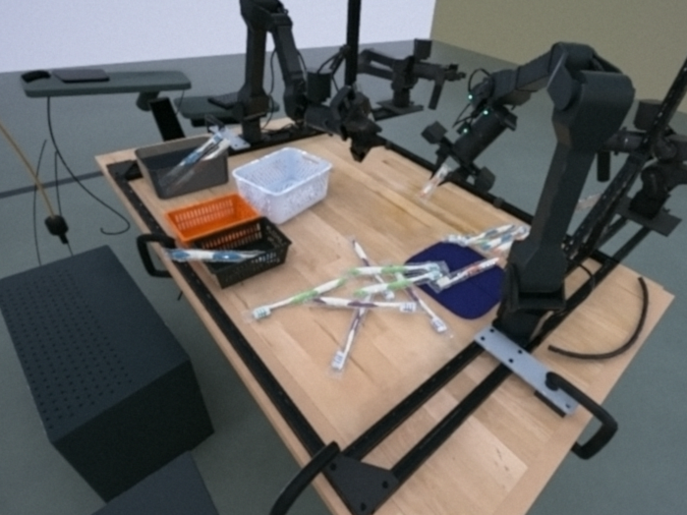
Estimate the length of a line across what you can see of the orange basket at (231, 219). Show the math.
True size ~ 16.0 cm
Edges: (176, 232), (244, 199)
Apparent size = sqrt((244 - 176)**2 + (232 - 199)**2) = 76 px
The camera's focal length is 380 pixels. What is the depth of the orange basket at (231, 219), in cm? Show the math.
Depth = focal length * true size / apparent size = 380 * 16.0 / 76 = 80.0 cm
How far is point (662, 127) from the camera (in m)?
0.680
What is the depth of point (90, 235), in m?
1.919
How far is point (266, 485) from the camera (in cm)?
112.7
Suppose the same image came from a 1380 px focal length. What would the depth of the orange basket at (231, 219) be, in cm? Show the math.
Depth = focal length * true size / apparent size = 1380 * 16.0 / 76 = 290.5 cm
